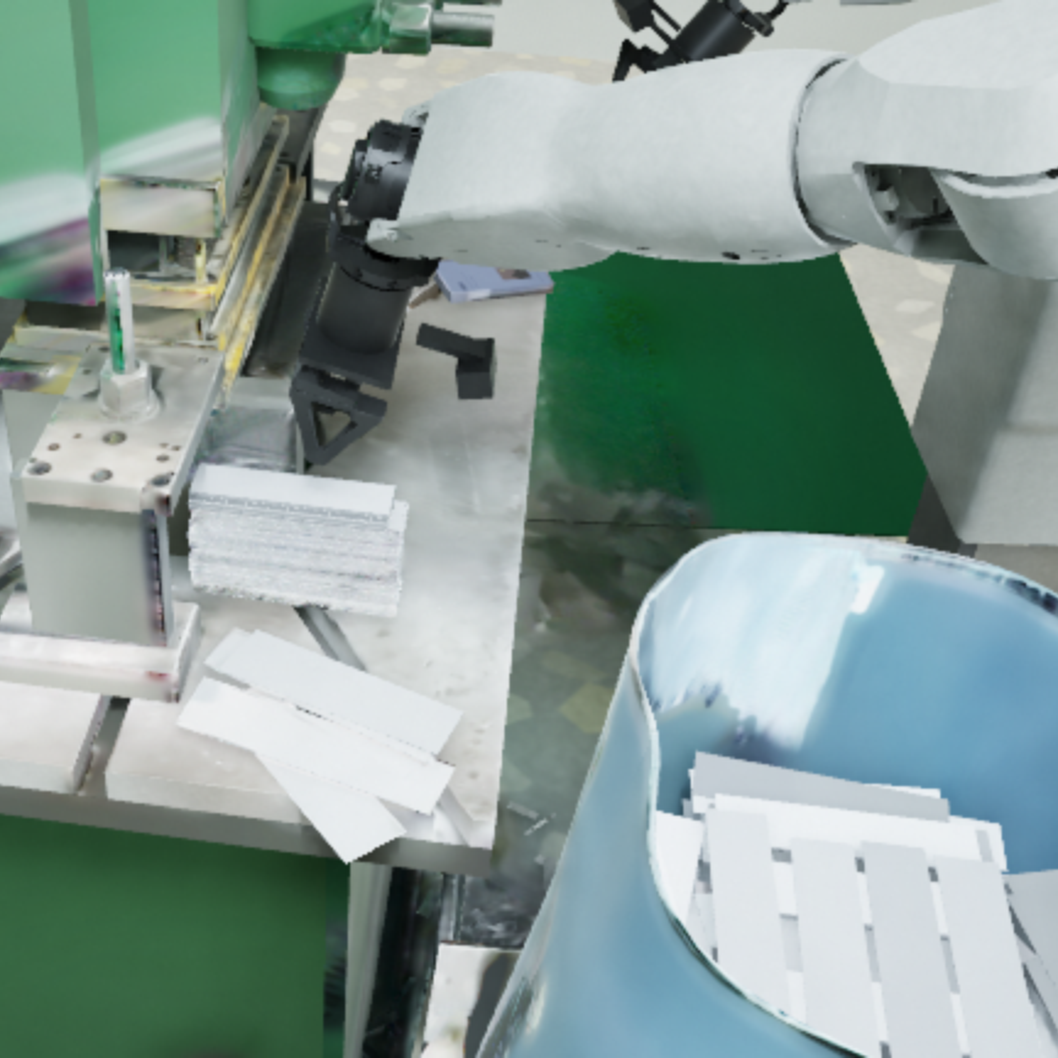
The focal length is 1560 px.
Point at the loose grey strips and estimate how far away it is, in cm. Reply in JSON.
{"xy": [277, 657], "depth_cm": 117.8}
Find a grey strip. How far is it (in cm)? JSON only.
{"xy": [1002, 1015], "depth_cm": 82.4}
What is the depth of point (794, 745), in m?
1.009
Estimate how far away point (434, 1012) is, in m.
1.123
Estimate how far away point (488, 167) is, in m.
0.884
